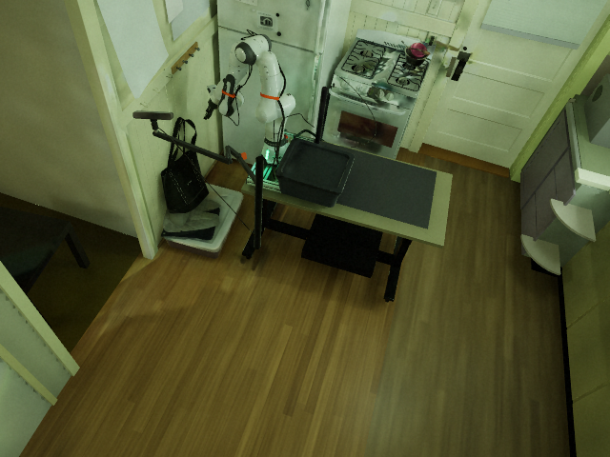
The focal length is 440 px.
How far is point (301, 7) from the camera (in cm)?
261.3
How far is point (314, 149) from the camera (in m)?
2.622
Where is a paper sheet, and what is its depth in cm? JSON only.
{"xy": [186, 14], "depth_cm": 253.3}
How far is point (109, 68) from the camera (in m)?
2.001
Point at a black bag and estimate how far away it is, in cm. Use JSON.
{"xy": [194, 190], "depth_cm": 311.3}
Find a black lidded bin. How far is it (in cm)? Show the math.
Location: (305, 166)
Edges: (283, 156), (347, 175)
Apparent span = sqrt((347 - 283)^2 + (175 - 156)^2) = 67 px
Physical span ≈ 38.7 cm
Distance = focal length * physical span / apparent span = 440 * 38.7 / 67 = 254.1 cm
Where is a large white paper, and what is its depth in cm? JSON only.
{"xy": [139, 42], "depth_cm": 211.5}
